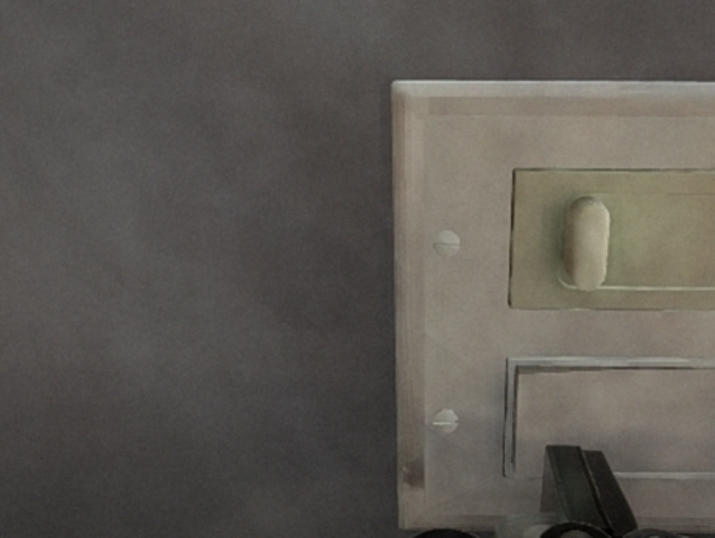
The distance separating the light switch at (641, 435) and the dimmer slider at (580, 212) is roughly 62 mm.
The distance between the camera and the dimmer slider at (580, 212) comes out to 181 mm.
The surface at (250, 448) and the surface at (544, 162) differ in depth, and the closer of them is the surface at (544, 162).
